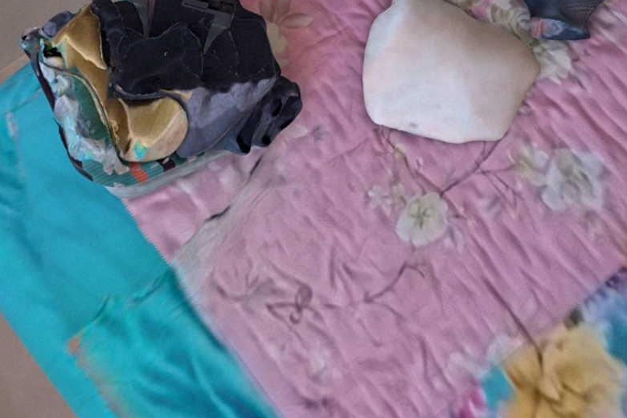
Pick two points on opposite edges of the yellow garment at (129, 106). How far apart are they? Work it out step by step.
True span ≈ 23.3 cm
Endpoints: (64, 24), (169, 155)
Span in the image = √((169 - 64)² + (155 - 24)²) = 168 px
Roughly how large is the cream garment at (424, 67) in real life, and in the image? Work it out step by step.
True span ≈ 26.4 cm
Endpoints: (367, 42), (518, 109)
Span in the image = √((518 - 367)² + (109 - 42)²) = 165 px
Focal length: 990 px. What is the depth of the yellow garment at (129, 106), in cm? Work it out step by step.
Depth = focal length × true span / span in the image = 990 × 23.3 / 168 = 137.3 cm
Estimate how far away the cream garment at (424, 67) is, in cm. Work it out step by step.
Depth = focal length × true span / span in the image = 990 × 26.4 / 165 = 158.4 cm
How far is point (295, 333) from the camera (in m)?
1.489
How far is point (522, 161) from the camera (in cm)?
155.4
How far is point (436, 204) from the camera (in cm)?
153.7
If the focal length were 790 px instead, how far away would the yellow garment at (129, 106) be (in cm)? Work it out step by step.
Depth = focal length × true span / span in the image = 790 × 23.3 / 168 = 109.6 cm
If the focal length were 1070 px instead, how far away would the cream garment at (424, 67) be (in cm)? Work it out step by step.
Depth = focal length × true span / span in the image = 1070 × 26.4 / 165 = 171.2 cm
